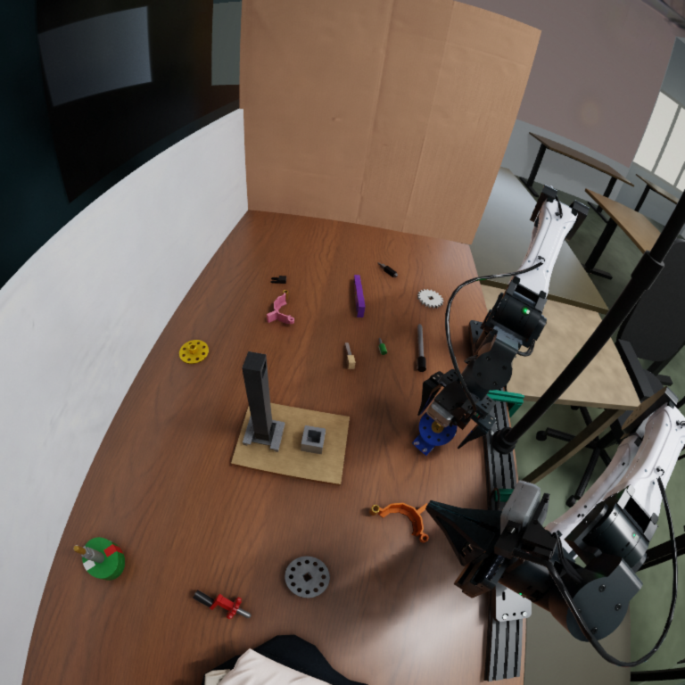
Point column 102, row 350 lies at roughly 55 centimetres from the camera.
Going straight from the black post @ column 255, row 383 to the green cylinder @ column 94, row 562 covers 42 centimetres.
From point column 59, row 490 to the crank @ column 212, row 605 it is 33 centimetres.
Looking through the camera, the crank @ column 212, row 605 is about 41 centimetres away.
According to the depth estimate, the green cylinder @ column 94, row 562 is 40 centimetres from the camera.
